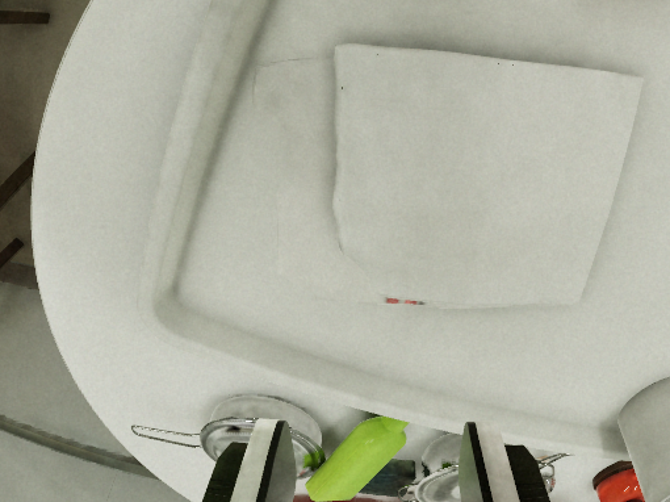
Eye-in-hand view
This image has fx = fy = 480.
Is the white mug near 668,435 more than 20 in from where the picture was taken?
No.
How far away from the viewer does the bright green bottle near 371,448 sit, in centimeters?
32.5 cm.
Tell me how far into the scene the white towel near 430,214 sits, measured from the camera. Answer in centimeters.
22.4 cm.
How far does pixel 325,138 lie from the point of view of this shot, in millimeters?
218 mm.
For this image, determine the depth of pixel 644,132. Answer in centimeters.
19.7 cm.
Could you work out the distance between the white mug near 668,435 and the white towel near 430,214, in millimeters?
257 mm.
